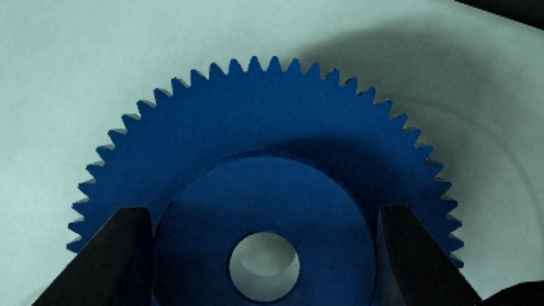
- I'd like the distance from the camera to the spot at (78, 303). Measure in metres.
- Looks like 0.106 m.
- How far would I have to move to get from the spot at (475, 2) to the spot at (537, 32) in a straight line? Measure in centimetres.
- The distance is about 1.4 cm.
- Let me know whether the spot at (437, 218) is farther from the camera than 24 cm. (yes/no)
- no
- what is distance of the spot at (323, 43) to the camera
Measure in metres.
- 0.168 m.
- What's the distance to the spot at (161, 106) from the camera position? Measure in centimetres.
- Close to 13.8 cm.
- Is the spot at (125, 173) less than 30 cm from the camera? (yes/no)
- yes
